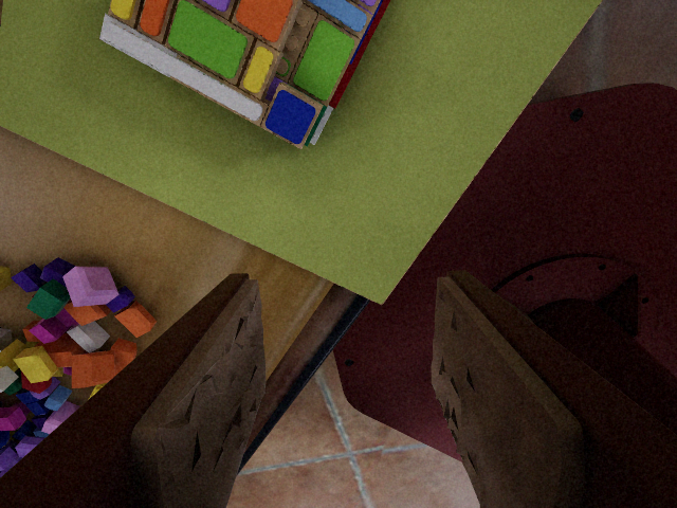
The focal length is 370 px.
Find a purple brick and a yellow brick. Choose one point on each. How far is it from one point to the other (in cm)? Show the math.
Purple brick: at (123, 301), depth ≈ 18.4 cm
Yellow brick: at (34, 361), depth ≈ 18.1 cm
Offset in the image plane ≈ 5.2 cm
Depth offset = 18.4 − 18.1 = 0.3 cm
Distance = √(offset in the image plane² + depth offset²) = √(5.2² + 0.3²) = 5.2 cm
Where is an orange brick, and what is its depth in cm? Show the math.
Position in the image: (129, 314)
Edges: (127, 328), (145, 309)
Size in pixels = √((145 − 127)² + (328 − 309)²) = 26 px
Actual size ≈ 1.4 cm
Distance = focal length × actual size / size in pixels = 370 × 1.4 / 26 = 19.9 cm
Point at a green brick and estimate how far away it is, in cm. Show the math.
Position in the image: (57, 297)
Edges: (39, 315), (61, 284)
Size in pixels = √((61 − 39)² + (315 − 284)²) = 38 px
Actual size ≈ 1.8 cm
Distance = focal length × actual size / size in pixels = 370 × 1.8 / 38 = 17.5 cm
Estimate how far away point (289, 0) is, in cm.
10.8
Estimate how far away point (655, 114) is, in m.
0.38
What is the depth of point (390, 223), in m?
0.17
